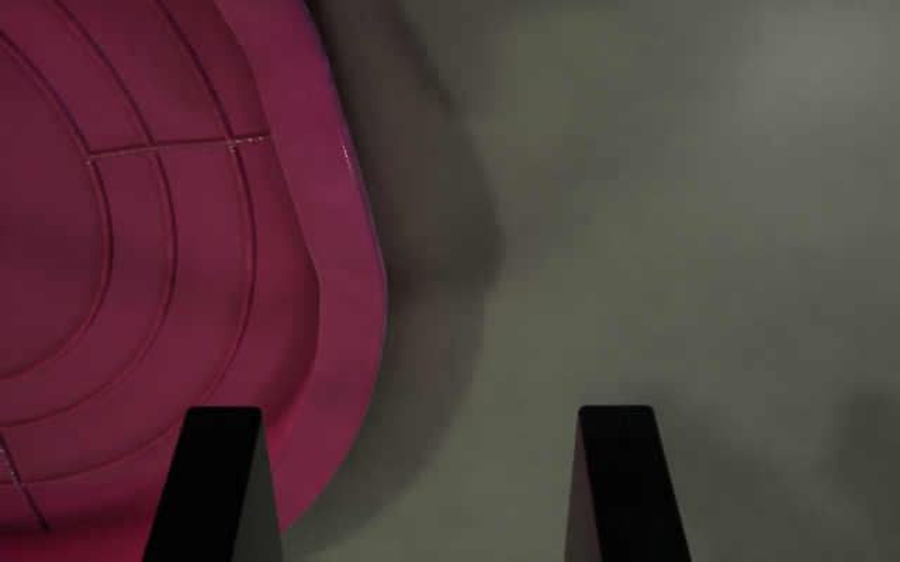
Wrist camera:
In the direction the gripper is pointing, how far off is pixel 658,191? Tell me briefly. Answer: About 5.9 centimetres.
In the direction the gripper is pointing, how far off is pixel 858,500? Tell me briefly. Answer: About 5.5 centimetres.
In the direction the gripper is pointing, how far off is pixel 620,384? Tell me briefly. Answer: About 5.9 centimetres.
Estimate how far pixel 658,191 sits to the left or right of the gripper tips. Tell me briefly. Answer: Looks like 3.3 centimetres to the right.
Side offset from my fingertips to pixel 620,384? Tell me briefly. Answer: That's 3.1 centimetres to the right.
What direction, left or right, puts the gripper in line with pixel 858,500? Tell me briefly. Answer: Should be right.
